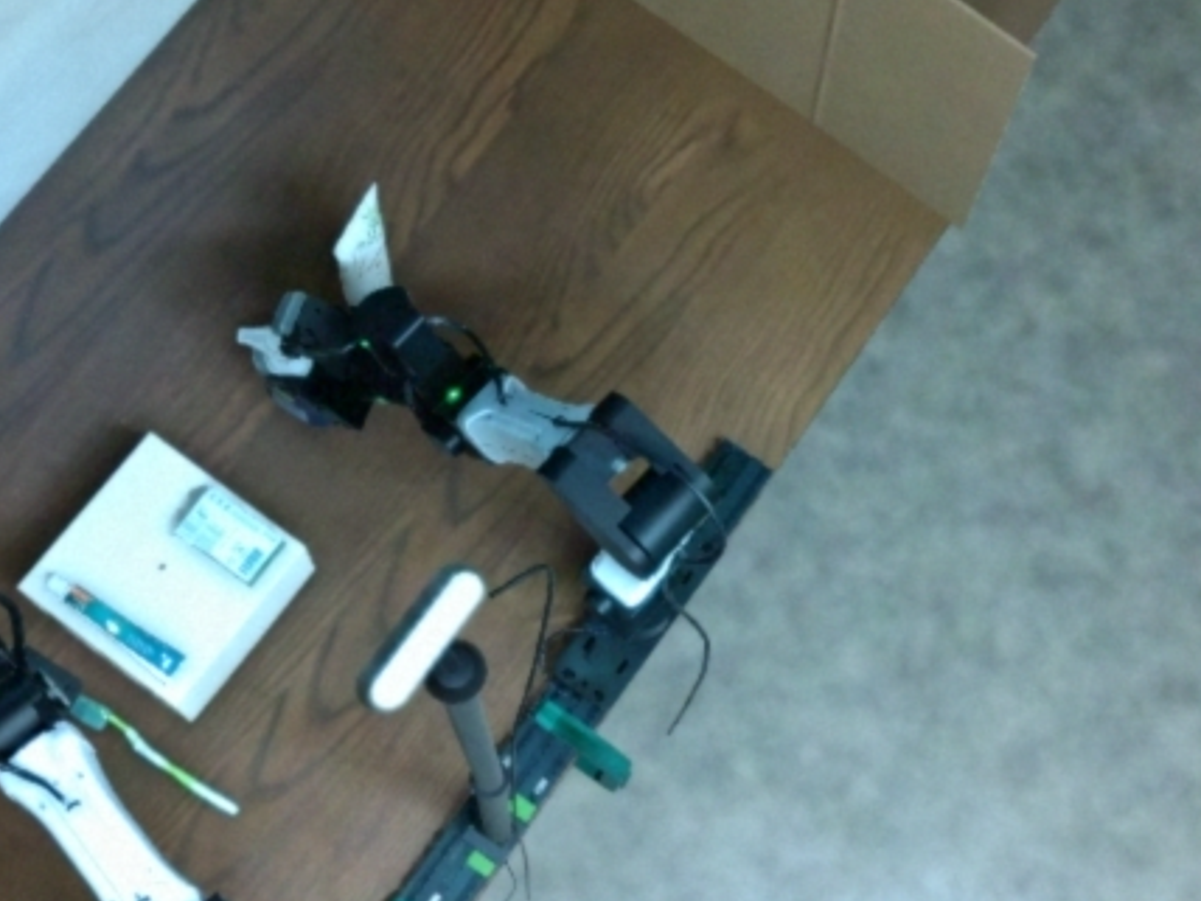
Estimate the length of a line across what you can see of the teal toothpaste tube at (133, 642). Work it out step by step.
Physical size ≈ 12.7 cm
Endpoints: (62, 594), (176, 671)
Size in pixels = sqrt((176 - 62)^2 + (671 - 594)^2) = 138 px
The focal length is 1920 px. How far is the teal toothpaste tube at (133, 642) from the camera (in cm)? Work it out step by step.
Depth = focal length * physical size / size in pixels = 1920 * 12.7 / 138 = 176.7 cm
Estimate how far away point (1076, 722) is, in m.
2.685
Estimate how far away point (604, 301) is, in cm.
201.4
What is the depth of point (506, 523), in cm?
193.9
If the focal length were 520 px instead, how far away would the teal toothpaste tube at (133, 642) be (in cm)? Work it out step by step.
Depth = focal length * physical size / size in pixels = 520 * 12.7 / 138 = 47.9 cm
